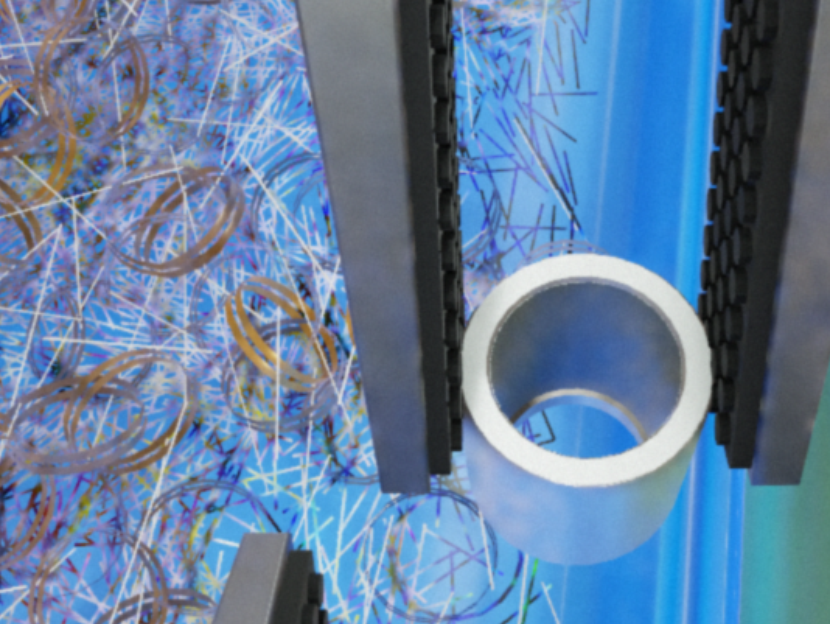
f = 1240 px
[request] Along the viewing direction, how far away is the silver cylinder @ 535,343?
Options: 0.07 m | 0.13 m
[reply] 0.13 m
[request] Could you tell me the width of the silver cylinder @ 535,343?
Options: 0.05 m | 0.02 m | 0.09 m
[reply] 0.02 m
